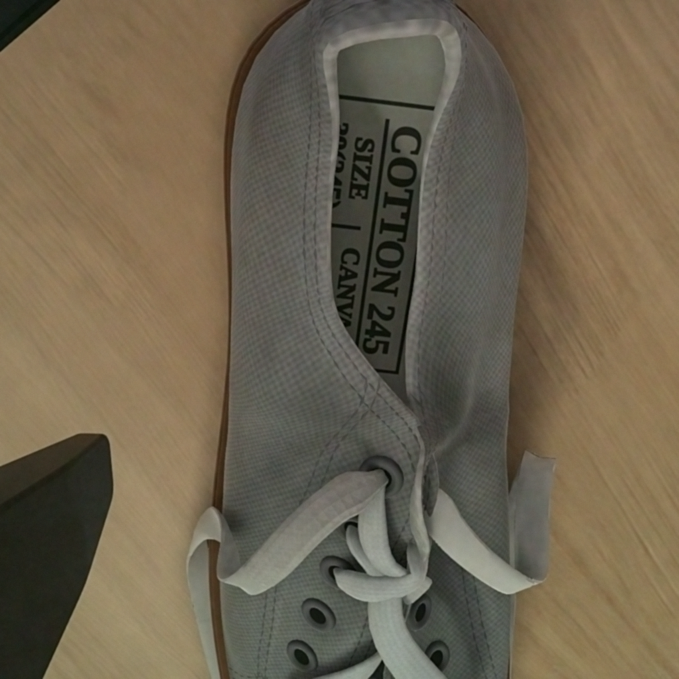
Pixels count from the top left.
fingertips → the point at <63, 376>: 5 inches.
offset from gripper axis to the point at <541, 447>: Move the gripper 2 inches to the right and 2 inches down.
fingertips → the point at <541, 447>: 5 inches.
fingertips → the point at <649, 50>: 5 inches.
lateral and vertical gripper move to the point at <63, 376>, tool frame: 3 inches to the left, 1 inch down.
